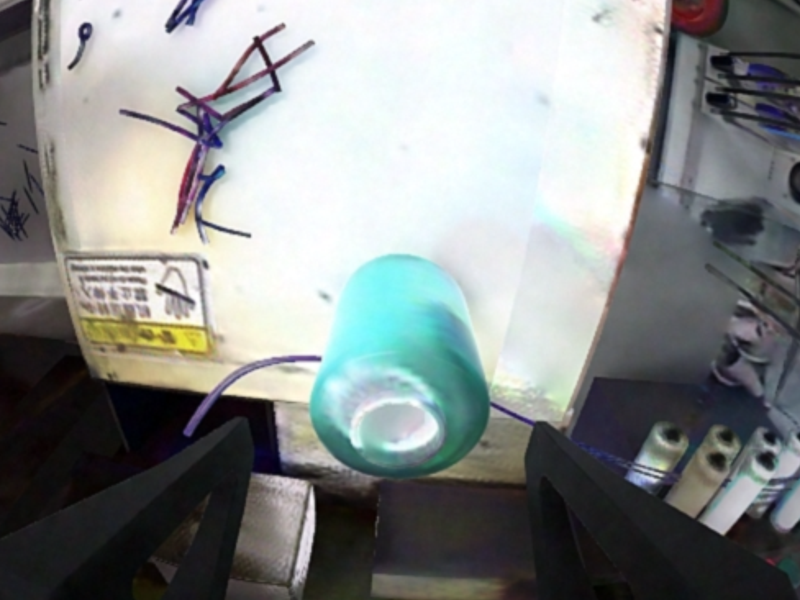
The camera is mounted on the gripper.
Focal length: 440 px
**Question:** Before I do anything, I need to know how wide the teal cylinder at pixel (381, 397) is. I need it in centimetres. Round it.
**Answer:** 5 cm

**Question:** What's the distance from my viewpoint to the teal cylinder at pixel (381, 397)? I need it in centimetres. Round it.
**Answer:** 11 cm

